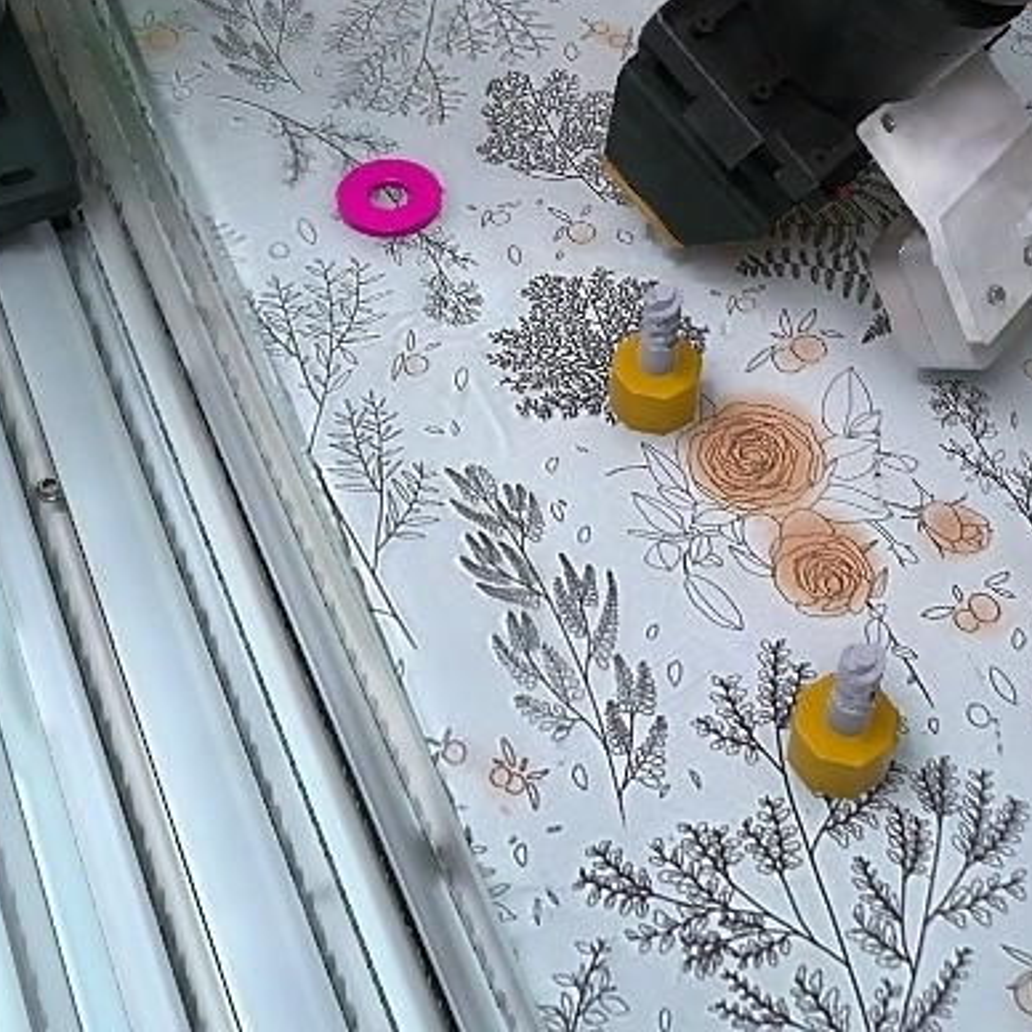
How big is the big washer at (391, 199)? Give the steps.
Actual span ≈ 3.2 cm
Opposite edges: (335, 199), (441, 199)
Span in pixels = 441 − 335 = 106 px
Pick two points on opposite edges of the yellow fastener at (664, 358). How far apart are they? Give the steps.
Actual span ≈ 2.4 cm
Opposite edges: (614, 351), (701, 364)
Span in pixels = √((701 − 614)² + (364 − 351)²) = 88 px
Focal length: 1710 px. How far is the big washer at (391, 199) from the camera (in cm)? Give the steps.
Depth = focal length × actual span ÷ span in pixels = 1710 × 3.2 ÷ 106 = 51.6 cm
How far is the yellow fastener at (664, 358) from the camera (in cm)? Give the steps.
Depth = focal length × actual span ÷ span in pixels = 1710 × 2.4 ÷ 88 = 46.6 cm
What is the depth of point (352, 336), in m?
0.491
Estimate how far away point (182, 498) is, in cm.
46.5
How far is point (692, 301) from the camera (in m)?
0.509
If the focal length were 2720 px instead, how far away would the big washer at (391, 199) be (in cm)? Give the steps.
Depth = focal length × actual span ÷ span in pixels = 2720 × 3.2 ÷ 106 = 82.1 cm
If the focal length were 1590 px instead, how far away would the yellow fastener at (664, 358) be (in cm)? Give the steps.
Depth = focal length × actual span ÷ span in pixels = 1590 × 2.4 ÷ 88 = 43.4 cm
